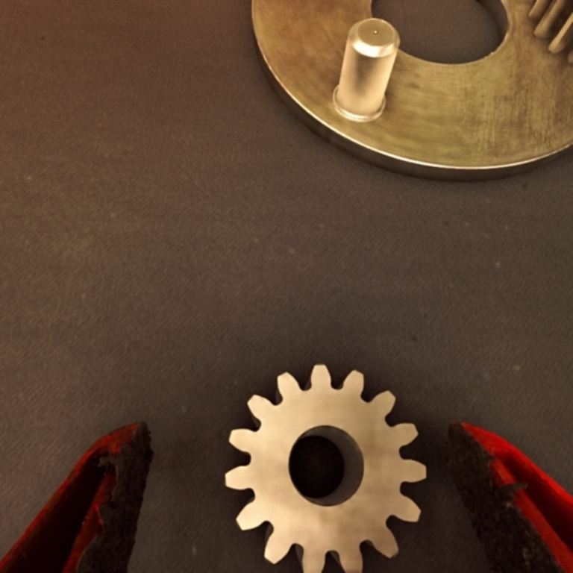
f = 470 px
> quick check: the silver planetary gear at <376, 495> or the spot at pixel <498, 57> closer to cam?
the silver planetary gear at <376, 495>
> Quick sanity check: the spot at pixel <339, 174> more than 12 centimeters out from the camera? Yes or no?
yes
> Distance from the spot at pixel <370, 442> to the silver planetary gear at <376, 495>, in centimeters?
1.0 centimeters
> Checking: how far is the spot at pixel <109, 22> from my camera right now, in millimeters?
175 millimeters
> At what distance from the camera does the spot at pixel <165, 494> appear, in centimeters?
11.7 centimeters
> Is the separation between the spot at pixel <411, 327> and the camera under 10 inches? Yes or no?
yes
